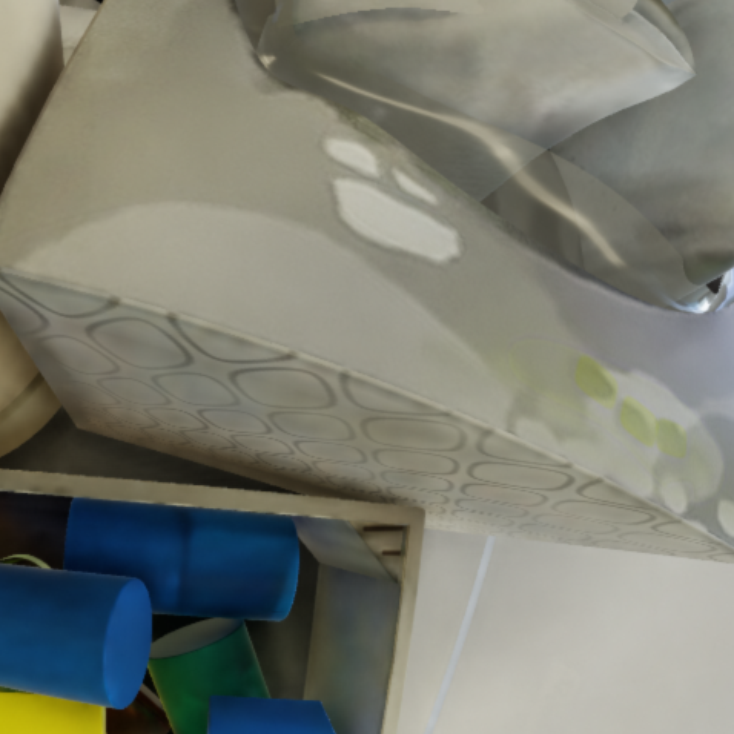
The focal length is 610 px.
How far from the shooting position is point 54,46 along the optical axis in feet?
0.20

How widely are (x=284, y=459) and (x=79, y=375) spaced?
4.8cm

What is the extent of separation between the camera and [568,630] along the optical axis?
16.8cm

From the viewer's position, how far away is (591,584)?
0.17 metres

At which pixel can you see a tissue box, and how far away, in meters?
(492,149), 0.067 meters

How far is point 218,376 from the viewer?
0.07m

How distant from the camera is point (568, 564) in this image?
17.6 centimetres

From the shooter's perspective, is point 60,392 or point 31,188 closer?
point 31,188

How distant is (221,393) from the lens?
0.08m

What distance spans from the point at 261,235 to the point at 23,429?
0.11 m

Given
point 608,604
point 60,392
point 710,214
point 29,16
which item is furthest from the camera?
point 608,604

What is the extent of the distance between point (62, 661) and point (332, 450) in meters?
0.07

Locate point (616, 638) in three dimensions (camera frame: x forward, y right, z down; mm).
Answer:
(163, 80, 75)

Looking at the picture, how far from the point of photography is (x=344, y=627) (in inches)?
5.93

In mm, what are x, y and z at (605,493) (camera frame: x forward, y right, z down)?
(71, 30, 14)

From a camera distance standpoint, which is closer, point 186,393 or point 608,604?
point 186,393

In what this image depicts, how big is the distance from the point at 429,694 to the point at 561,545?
0.06 m

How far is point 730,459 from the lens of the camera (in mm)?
79
